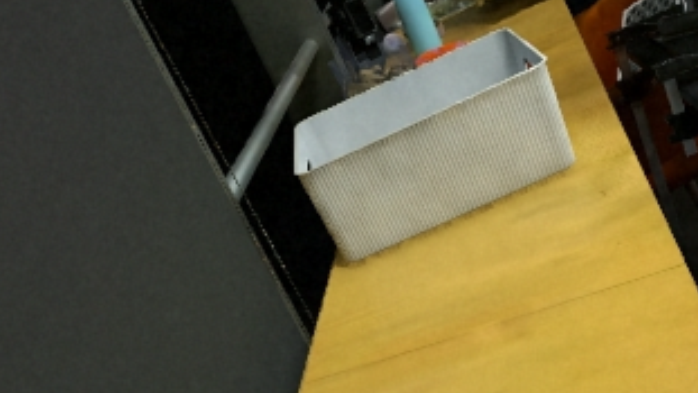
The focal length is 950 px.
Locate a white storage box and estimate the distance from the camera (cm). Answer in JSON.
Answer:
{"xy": [411, 140], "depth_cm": 132.5}

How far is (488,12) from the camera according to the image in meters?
2.458

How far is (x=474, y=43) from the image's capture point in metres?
1.571

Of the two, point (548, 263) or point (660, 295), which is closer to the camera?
point (660, 295)

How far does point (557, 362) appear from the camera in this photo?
3.122 ft

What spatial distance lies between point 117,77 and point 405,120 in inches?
25.08

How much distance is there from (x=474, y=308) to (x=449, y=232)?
0.240 meters

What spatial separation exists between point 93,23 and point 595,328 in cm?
63.4

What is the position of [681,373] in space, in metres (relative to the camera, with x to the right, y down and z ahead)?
(0.296, 0.159, 0.856)

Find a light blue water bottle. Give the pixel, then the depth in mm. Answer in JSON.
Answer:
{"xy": [409, 1], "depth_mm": 2235}

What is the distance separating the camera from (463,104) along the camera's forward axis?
1313mm

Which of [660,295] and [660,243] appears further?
[660,243]

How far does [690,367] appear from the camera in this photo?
0.859 metres

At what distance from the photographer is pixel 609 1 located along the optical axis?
245.1cm

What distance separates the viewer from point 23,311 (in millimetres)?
755

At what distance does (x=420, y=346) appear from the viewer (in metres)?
1.095

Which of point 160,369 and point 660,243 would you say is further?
point 660,243

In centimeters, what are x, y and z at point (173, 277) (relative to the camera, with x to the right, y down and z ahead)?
(-18.9, 8.8, 102.3)

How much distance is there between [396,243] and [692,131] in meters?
0.480
